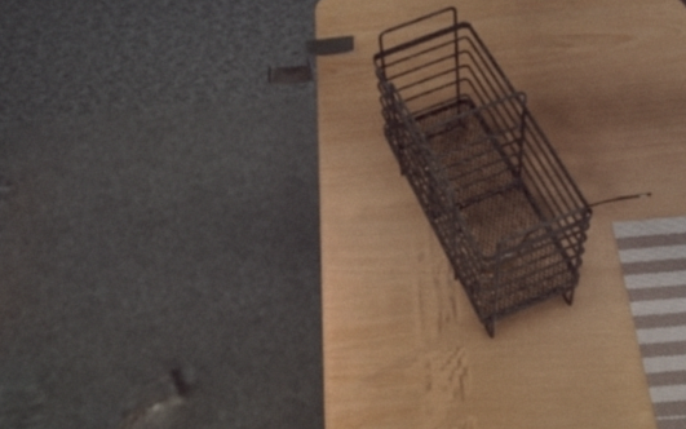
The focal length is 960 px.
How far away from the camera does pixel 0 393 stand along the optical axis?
1436 mm

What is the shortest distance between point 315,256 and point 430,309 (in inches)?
30.12

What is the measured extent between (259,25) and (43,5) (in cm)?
44.5

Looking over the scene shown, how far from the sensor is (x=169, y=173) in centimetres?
161.8

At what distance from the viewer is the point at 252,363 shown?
1416 millimetres

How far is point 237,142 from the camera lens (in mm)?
1637

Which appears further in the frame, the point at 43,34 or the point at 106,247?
the point at 43,34

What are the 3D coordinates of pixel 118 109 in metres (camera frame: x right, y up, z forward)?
(-0.401, 0.188, 1.707)

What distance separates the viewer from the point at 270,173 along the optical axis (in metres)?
1.595

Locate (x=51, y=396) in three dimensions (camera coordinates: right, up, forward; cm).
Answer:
(-42.9, -26.6, 142.5)

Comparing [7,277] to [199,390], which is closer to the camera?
[199,390]

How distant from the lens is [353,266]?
0.771 metres

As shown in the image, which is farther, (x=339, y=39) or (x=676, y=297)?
(x=339, y=39)

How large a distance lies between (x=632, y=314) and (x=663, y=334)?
0.026m

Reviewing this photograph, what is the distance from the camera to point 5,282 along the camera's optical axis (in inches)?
60.59

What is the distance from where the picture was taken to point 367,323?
743 mm

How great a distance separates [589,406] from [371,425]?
15.6 centimetres
